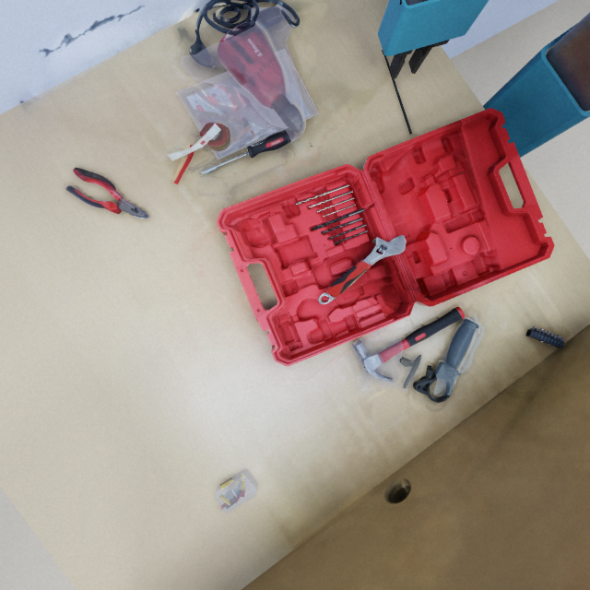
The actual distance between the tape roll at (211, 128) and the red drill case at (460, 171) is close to 19 inches.
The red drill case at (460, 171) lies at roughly 23 inches from the camera.
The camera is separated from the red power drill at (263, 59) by 22 inches.
